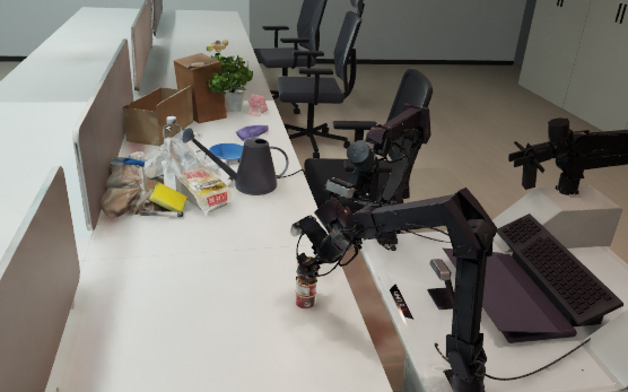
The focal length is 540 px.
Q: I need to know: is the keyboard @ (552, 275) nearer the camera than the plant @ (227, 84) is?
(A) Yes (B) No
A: (A) Yes
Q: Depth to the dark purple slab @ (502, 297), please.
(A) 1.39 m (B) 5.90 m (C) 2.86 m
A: (A) 1.39 m
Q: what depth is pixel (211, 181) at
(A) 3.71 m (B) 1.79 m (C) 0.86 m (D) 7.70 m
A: (B) 1.79 m
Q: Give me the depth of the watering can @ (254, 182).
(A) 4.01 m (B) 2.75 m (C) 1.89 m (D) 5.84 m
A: (C) 1.89 m
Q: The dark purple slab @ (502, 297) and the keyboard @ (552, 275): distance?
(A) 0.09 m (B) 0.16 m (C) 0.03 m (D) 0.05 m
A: (B) 0.16 m
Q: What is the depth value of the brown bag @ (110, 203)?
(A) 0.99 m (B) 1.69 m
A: (B) 1.69 m
